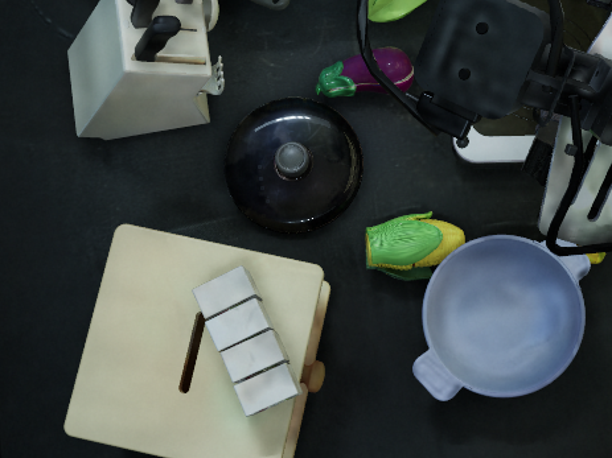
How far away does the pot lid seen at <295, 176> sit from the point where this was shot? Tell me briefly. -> It's 0.718 m away.
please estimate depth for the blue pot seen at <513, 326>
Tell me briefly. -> 0.696 m or so.
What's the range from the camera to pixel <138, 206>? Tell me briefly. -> Looks like 0.743 m.
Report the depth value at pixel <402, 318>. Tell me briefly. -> Depth: 0.708 m.
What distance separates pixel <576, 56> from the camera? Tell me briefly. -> About 0.376 m.
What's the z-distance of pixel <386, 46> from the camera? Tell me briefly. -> Looks like 0.751 m.
